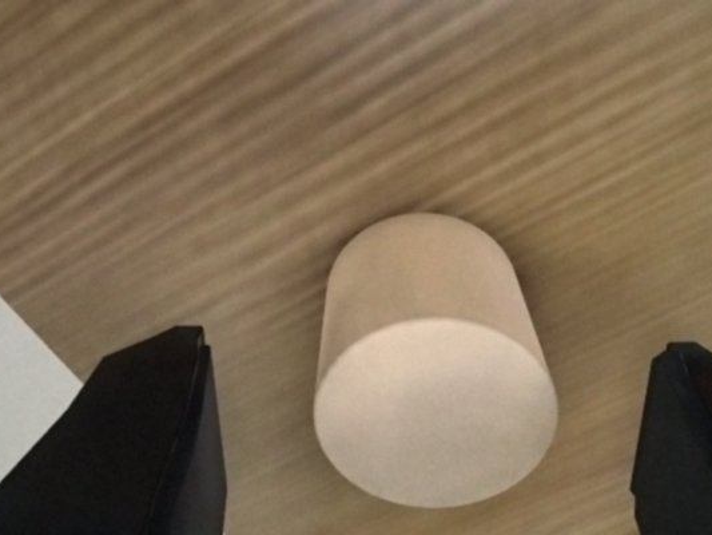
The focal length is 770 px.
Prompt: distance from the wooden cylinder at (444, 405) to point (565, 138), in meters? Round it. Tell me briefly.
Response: About 0.04 metres apart.

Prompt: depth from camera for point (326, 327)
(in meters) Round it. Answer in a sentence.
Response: I'd say 0.10 metres.

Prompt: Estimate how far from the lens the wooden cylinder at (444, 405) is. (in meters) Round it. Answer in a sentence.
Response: Its depth is about 0.09 metres.

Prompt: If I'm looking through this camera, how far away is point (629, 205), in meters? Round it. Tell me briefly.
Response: Somewhere near 0.11 metres.

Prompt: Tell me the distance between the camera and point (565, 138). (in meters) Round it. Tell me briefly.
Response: Somewhere near 0.11 metres.

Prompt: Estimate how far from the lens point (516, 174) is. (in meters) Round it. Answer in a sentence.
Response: Point (516, 174) sits about 0.11 metres away.

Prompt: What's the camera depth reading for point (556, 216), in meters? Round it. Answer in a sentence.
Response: It's 0.11 metres away.

